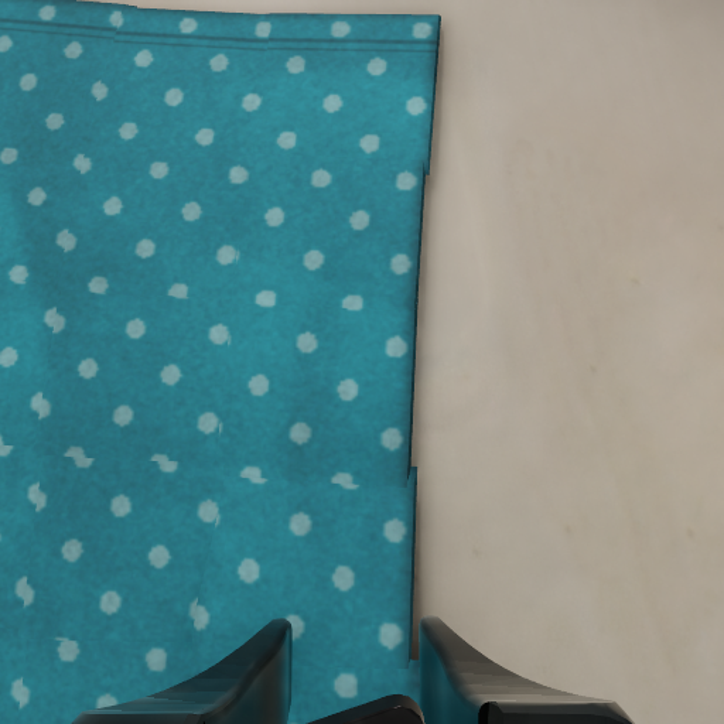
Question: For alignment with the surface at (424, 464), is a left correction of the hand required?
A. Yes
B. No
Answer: B

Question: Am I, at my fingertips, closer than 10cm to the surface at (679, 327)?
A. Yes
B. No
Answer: B

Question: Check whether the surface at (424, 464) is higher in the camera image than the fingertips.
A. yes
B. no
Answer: A

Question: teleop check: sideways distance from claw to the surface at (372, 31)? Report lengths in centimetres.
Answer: right by 0.6cm

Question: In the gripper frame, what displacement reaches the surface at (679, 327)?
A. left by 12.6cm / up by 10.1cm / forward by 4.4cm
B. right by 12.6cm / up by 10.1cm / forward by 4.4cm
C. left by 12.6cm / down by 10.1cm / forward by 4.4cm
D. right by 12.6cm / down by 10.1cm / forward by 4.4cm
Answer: B

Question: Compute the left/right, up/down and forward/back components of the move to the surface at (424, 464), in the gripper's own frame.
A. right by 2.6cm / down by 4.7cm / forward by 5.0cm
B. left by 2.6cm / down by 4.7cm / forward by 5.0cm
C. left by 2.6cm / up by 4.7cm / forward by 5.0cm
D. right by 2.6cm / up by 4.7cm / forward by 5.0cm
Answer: D

